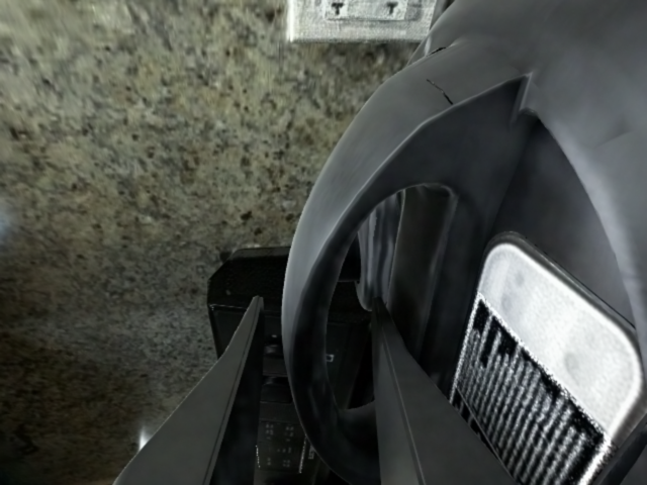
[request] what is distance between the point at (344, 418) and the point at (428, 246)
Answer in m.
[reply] 0.093 m
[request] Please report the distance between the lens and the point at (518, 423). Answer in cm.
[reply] 10.8 cm
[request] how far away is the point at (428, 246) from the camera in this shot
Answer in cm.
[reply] 12.3 cm
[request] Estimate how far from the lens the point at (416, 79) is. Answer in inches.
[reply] 4.4 in
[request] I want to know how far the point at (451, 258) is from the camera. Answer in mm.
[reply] 118 mm
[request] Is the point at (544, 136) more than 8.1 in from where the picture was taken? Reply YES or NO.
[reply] NO
